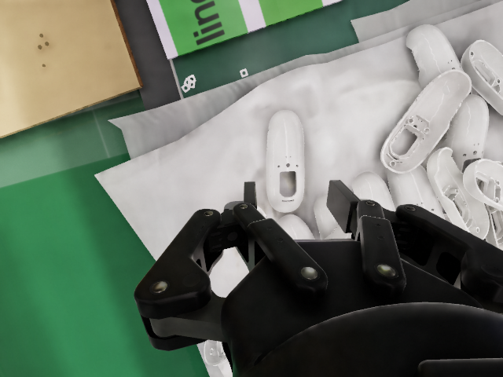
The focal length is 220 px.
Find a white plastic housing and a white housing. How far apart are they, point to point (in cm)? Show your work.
White plastic housing: at (435, 126), depth: about 20.8 cm
White housing: at (284, 136), depth: about 20.2 cm
Difference in the image plane: about 14.1 cm
Depth difference = 20.8 - 20.2 = 0.6 cm
Straight-line distance = sqrt(difference in the image plane^2 + depth difference^2) = sqrt(14.1^2 + 0.6^2) = 14.1 cm
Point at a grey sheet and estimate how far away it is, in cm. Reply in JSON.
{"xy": [389, 20], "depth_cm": 21.8}
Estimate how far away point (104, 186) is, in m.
0.213
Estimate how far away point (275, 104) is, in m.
0.214
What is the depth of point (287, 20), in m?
0.218
